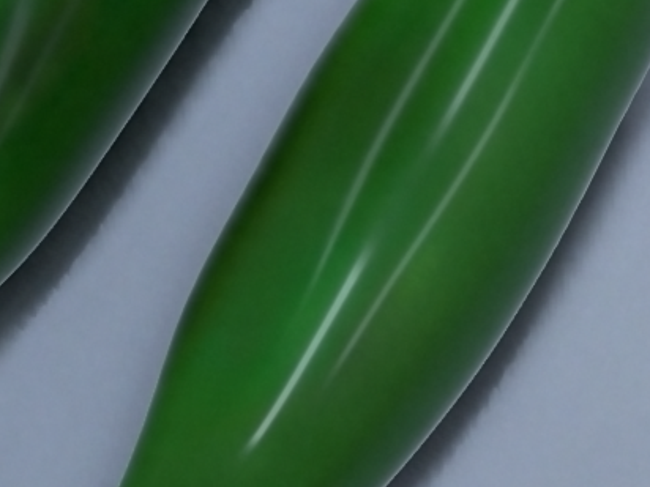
How far into the scene is the green pepper seen at (x=412, y=251), counting from the camera?
[A] 14.9 cm
[B] 23.9 cm
=> B
What's the camera's distance to point (x=385, y=268)?
[A] 77.0 cm
[B] 23.8 cm
[C] 52.1 cm
[D] 35.2 cm
=> B
how far away is point (x=549, y=18) from the green pepper seen at (x=412, y=251)
[A] 2.0 cm
[B] 6.8 cm
[C] 12.7 cm
[D] 3.7 cm
=> D
I need to know: is point (x=355, y=330) over 55 cm from the camera?
[A] No
[B] Yes
=> A
Tell me the distance from the viewpoint to point (x=549, y=18).
[A] 24.7 cm
[B] 46.3 cm
[C] 13.2 cm
=> A
